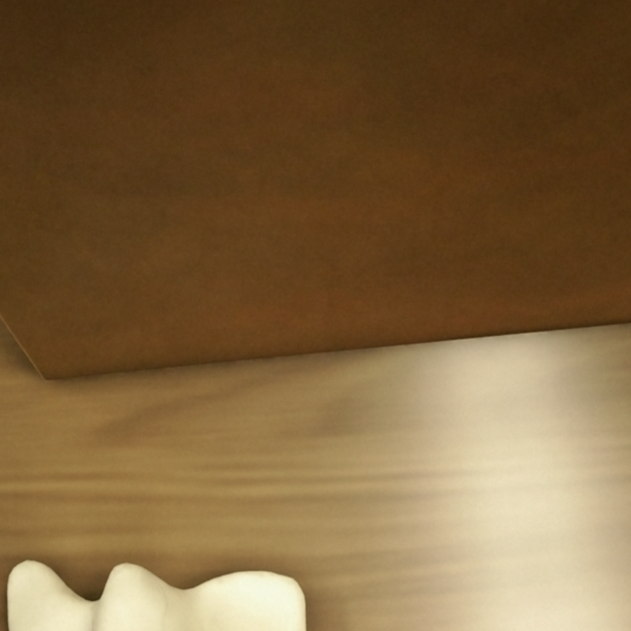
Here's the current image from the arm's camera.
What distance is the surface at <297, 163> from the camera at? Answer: ~8.7 in
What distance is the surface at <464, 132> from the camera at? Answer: ~8.6 in
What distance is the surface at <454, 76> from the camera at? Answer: ~7.8 in
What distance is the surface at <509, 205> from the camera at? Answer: ~10.0 in
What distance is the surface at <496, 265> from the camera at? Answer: ~11.3 in
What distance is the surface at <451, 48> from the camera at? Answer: ~7.5 in
